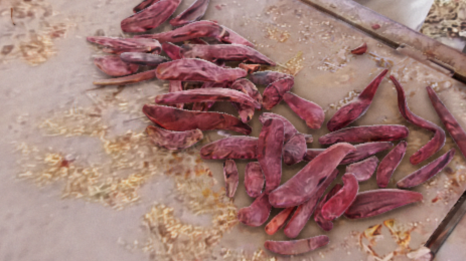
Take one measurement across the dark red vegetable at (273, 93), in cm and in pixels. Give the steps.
Physical span ≈ 6.0 cm
Opposite edges: (262, 104), (290, 77)
Span in the image = √((290 − 262)² + (104 − 77)²) = 39 px
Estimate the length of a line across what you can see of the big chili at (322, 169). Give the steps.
Physical span ≈ 14.0 cm
Opposite edges: (274, 207), (353, 145)
Span in the image = √((353 − 274)² + (207 − 145)²) = 100 px
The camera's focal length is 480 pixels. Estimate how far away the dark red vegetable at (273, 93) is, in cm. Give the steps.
Depth = focal length × physical span ÷ span in the image = 480 × 6.0 ÷ 39 = 73.8 cm
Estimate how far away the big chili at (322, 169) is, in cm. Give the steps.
Depth = focal length × physical span ÷ span in the image = 480 × 14.0 ÷ 100 = 67.2 cm
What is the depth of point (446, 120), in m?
0.677
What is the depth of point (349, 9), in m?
0.809
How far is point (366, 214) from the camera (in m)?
0.645
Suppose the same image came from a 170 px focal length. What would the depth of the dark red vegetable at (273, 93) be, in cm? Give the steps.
Depth = focal length × physical span ÷ span in the image = 170 × 6.0 ÷ 39 = 26.2 cm
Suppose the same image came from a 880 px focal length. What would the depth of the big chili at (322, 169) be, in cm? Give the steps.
Depth = focal length × physical span ÷ span in the image = 880 × 14.0 ÷ 100 = 123.2 cm
